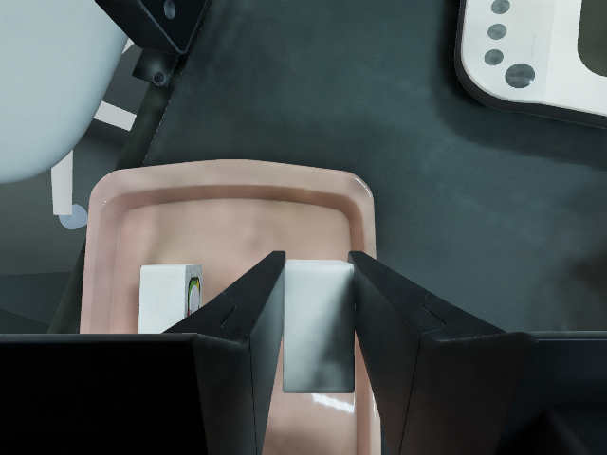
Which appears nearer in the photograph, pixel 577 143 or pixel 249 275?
pixel 249 275

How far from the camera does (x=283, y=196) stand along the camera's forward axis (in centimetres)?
18.7

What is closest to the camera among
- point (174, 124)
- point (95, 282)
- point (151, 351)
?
point (151, 351)

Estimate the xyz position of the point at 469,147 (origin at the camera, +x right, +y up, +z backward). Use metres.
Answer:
(0.097, 0.047, -0.201)

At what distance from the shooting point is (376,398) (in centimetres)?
8.3

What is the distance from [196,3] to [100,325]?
0.591 feet

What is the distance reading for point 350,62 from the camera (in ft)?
0.666

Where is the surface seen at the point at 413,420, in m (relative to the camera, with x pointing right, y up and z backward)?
(0.020, -0.036, -0.063)

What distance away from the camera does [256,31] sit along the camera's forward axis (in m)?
0.202

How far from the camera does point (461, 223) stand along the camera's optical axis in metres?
0.197

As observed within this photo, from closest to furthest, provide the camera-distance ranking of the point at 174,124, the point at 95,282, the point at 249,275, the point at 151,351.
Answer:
the point at 151,351, the point at 249,275, the point at 95,282, the point at 174,124

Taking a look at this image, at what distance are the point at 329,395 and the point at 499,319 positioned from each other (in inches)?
4.09

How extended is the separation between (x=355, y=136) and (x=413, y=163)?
0.121 ft

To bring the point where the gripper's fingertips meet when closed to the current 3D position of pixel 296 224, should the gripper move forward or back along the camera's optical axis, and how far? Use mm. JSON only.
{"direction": "forward", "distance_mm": 80}

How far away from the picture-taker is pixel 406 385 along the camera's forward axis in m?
0.065

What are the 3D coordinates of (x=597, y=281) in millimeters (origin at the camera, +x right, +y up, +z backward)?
(169, -31, -197)

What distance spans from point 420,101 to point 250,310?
0.598 ft

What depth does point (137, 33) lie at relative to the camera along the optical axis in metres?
0.179

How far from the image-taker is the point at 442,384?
0.052 meters

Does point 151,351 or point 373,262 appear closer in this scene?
point 151,351

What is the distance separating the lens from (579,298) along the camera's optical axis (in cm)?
19.6

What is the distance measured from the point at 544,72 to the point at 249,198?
16.4cm

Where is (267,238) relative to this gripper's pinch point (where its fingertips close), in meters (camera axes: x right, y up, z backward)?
(-0.022, 0.007, -0.078)

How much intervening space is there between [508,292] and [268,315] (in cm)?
17.4

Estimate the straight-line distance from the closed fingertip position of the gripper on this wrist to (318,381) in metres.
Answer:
0.034

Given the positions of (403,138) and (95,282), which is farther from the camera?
(403,138)

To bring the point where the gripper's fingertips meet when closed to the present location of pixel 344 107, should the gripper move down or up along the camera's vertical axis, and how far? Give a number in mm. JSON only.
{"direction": "up", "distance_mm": 83}
